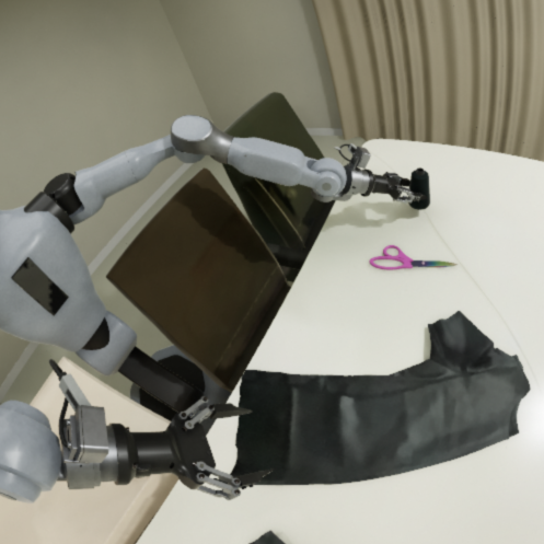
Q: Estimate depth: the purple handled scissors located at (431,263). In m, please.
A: around 0.725 m
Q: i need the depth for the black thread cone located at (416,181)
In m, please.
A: around 0.752 m
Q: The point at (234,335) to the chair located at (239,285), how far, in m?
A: around 0.169 m
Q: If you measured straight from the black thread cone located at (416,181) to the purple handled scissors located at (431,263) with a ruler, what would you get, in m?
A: around 0.224 m
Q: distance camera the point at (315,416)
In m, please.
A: around 0.580 m
